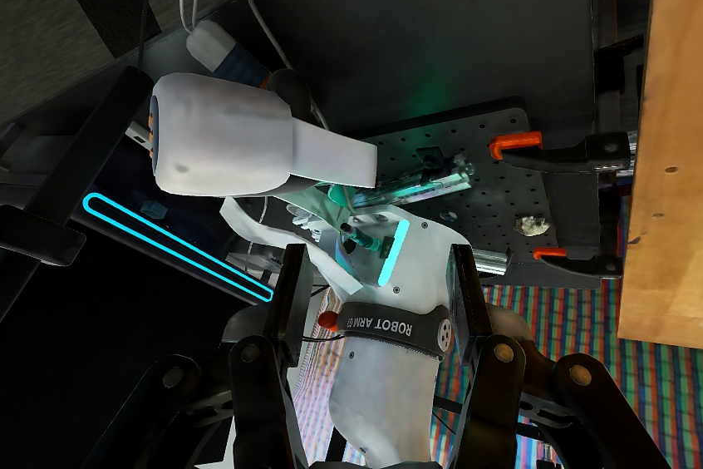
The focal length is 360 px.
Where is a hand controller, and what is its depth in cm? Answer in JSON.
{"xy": [226, 52], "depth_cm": 28.6}
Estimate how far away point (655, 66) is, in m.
0.236
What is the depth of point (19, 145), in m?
0.640
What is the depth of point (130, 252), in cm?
49.3
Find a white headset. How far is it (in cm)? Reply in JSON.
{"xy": [198, 134], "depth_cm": 22.7}
